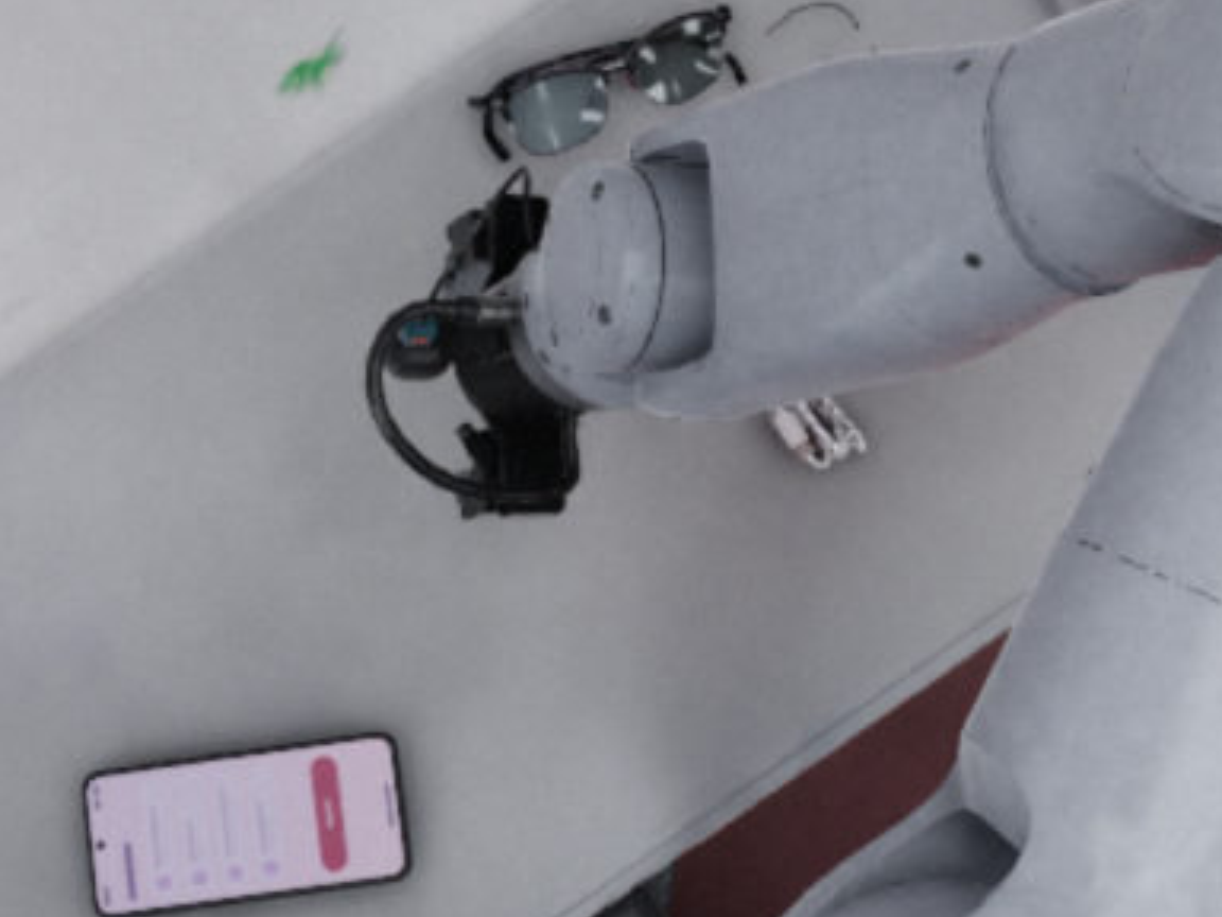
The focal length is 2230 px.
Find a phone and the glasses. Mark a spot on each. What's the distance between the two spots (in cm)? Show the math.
Phone: at (160, 858), depth ≈ 108.5 cm
Glasses: at (673, 58), depth ≈ 112.3 cm
Difference in the image plane ≈ 47.0 cm
Depth difference = 112.3 - 108.5 = 3.8 cm
Total distance = √(difference in the image plane² + depth difference²) = √(47.0² + 3.8²) = 47.2 cm
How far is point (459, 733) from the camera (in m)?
1.095
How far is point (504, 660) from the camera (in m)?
1.100
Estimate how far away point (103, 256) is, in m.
1.085
